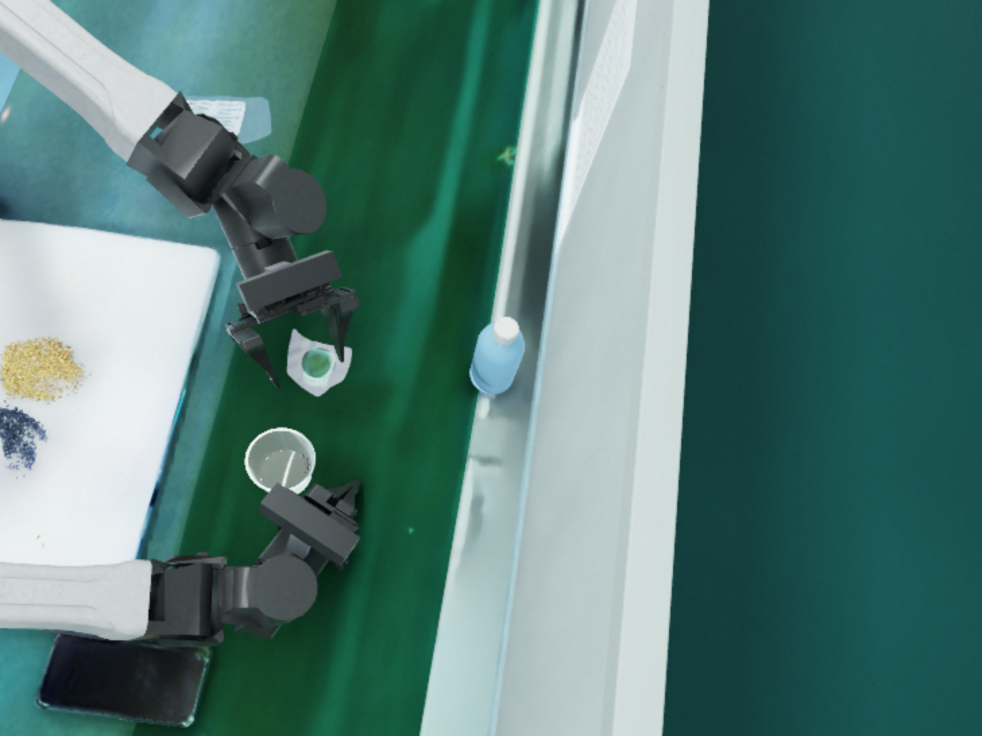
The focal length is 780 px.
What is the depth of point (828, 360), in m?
1.075
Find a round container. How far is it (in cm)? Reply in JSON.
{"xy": [283, 464], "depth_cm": 88.6}
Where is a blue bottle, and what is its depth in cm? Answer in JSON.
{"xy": [491, 351], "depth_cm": 86.1}
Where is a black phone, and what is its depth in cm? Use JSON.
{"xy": [88, 688], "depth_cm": 77.0}
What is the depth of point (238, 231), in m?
0.754
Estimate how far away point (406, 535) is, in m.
0.890
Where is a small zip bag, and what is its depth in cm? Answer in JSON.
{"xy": [314, 363], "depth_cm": 92.8}
